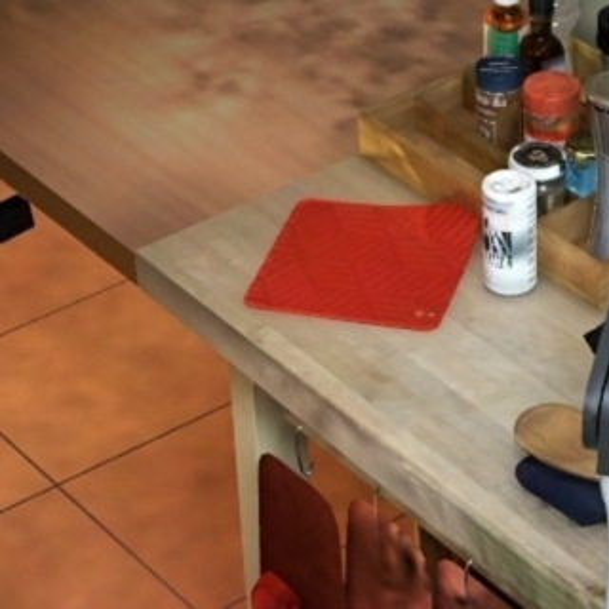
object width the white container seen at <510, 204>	0.05 meters
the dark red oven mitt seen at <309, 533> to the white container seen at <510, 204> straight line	0.37 meters
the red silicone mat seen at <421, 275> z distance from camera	2.50 meters
